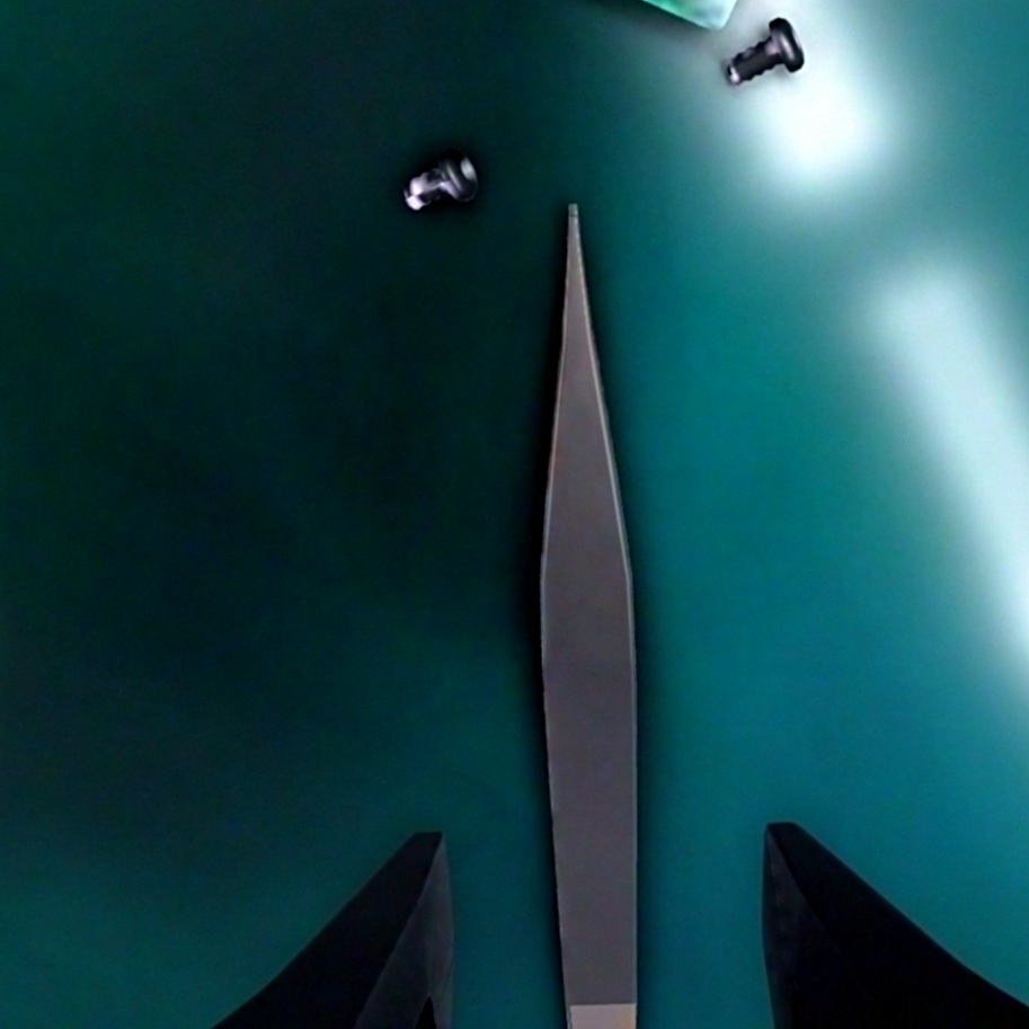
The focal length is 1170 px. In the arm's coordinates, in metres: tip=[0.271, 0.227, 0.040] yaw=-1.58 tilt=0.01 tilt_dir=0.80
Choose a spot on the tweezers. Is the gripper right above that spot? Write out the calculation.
Tweezers: pixel (594, 867)
Spot straight below the gripper: (600, 751)
Offset right in the image ~ -0.001 m
Offset up in the image ~ -0.017 m
Image right, in the arm's axes = (cos(yaw), sin(yaw)) = (cos(-1.58), sin(-1.58)) = (-0.009, -1.000)
Image up, in the arm's axes = (-sin(yaw), cos(yaw)) = (1.000, -0.009)
Move = offset right * image right + offset up * image up = -0.001 * (-0.009, -1.000) + (-0.017) * (1.000, -0.009) = (-0.017, 0.001) m
Goal = tip + move = (0.271, 0.227) + (-0.017, 0.001) = (0.254, 0.228) m
Length of the move = sqrt((-0.017)**2 + 0.001**2) = 0.017 m
Lined up (within 0.02 m)? 0.017 < 0.02, so yes
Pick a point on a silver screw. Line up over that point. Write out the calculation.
Silver screw: pixel (441, 180)
Spot straight below the gripper: (600, 751)
Offset right in the image ~ -0.014 m
Offset up in the image ~ 0.064 m
Image right, in the arm's axes = (cos(yaw), sin(yaw)) = (cos(-1.58), sin(-1.58)) = (-0.009, -1.000)
Image up, in the arm's axes = (-sin(yaw), cos(yaw)) = (1.000, -0.009)
Move = offset right * image right + offset up * image up = -0.014 * (-0.009, -1.000) + 0.064 * (1.000, -0.009) = (0.064, 0.013) m
Goal = tip + move = (0.271, 0.227) + (0.064, 0.013) = (0.335, 0.240) m
Length of the move = sqrt(0.064**2 + 0.013**2) = 0.065 m
Lined up to begin with (within 0.02 m)? 0.065 >= 0.02, so no
